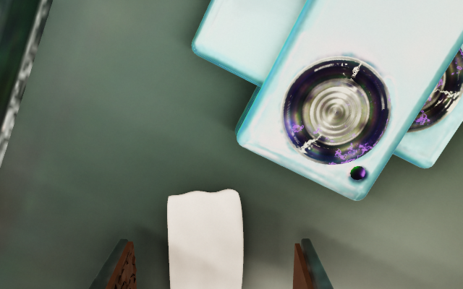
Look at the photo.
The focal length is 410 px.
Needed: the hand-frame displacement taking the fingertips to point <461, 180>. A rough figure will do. The move is 0.11 m to the right, 0.03 m up and 0.02 m forward.
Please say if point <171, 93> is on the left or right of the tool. It's left for point <171, 93>.
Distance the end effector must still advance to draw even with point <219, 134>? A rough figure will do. Point <219, 134>: 0.02 m.
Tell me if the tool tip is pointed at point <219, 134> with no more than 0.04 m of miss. Nope.
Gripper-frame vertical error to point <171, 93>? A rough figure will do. Approximately 0.07 m up.
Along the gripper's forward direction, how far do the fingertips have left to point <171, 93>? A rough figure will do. Around 0.02 m to go.
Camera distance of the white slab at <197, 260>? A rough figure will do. 0.19 m, roughly.
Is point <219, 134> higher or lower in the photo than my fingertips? In the photo, point <219, 134> appears higher than the fingertips.
